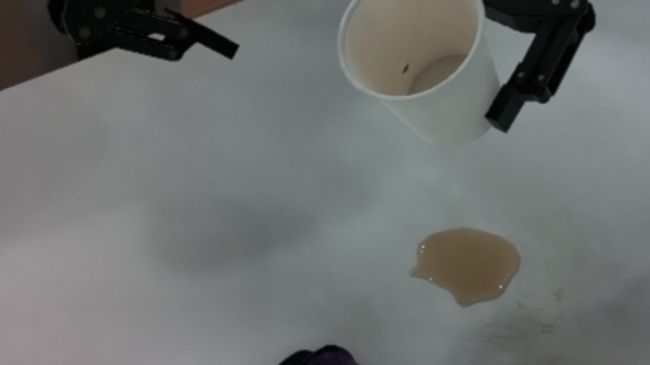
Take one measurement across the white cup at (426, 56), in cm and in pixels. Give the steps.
Actual size ≈ 6.9 cm
Opposite edges: (345, 74), (489, 43)
Size in the image = √((489 - 345)² + (74 - 43)²) = 147 px
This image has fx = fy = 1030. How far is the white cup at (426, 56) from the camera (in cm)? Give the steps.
Distance = focal length · actual size / size in the image = 1030 · 6.9 / 147 = 48.3 cm
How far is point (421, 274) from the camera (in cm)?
68.4
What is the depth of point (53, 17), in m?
0.428
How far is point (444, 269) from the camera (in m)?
0.687
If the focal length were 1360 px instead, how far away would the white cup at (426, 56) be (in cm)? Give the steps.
Distance = focal length · actual size / size in the image = 1360 · 6.9 / 147 = 63.8 cm
